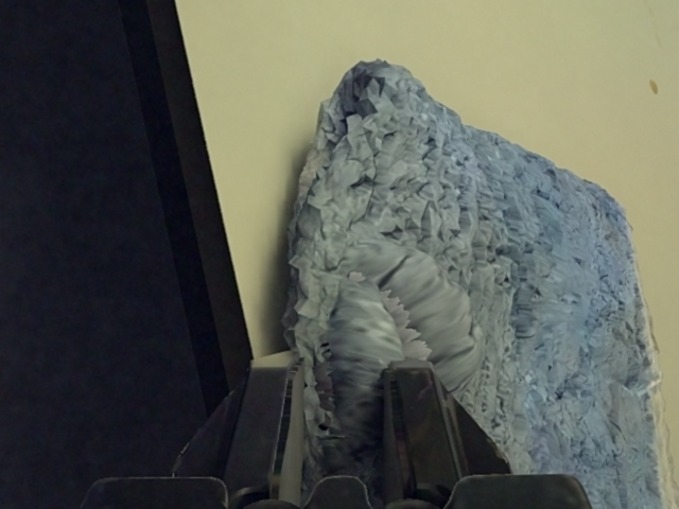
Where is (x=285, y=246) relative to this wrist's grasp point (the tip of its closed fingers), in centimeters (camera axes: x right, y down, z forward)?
(-1.2, -2.2, 2.5)

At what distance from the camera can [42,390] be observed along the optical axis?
2.795 feet

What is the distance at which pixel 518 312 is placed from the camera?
0.518ft

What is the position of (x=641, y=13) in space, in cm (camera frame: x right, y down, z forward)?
(15.9, -12.7, 36.4)

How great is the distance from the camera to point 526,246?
0.16 metres

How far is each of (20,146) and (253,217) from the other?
888mm

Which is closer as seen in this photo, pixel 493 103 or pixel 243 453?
pixel 243 453

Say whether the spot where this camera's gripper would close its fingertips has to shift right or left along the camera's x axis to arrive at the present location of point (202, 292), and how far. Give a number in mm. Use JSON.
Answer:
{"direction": "left", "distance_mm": 40}

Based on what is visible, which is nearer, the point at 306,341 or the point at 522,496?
the point at 522,496

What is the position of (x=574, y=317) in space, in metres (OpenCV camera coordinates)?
(0.058, 0.016, 0.170)

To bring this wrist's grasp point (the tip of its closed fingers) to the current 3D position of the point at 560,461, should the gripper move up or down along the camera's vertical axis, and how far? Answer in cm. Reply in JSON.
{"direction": "down", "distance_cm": 2.7}

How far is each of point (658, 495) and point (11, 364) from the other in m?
0.82

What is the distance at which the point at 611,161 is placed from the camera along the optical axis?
0.28 metres

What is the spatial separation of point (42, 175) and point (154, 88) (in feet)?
2.63

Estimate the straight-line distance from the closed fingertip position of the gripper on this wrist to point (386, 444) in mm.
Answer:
28

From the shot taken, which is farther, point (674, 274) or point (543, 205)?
point (674, 274)

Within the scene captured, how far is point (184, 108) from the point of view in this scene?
0.533ft

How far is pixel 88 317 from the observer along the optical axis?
917 millimetres

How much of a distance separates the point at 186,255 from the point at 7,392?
730 mm

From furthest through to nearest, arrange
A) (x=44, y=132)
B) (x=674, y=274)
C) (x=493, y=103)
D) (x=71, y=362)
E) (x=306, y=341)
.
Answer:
1. (x=44, y=132)
2. (x=71, y=362)
3. (x=674, y=274)
4. (x=493, y=103)
5. (x=306, y=341)

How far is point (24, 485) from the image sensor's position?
2.648 feet

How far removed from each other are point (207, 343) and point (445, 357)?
96 mm

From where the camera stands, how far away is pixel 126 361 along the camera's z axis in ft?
3.06

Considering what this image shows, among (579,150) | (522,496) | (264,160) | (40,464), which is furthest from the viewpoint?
(40,464)

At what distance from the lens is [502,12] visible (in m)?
0.26

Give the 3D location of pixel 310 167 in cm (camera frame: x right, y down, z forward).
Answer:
(-0.6, -1.9, 14.7)

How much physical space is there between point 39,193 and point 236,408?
0.92m
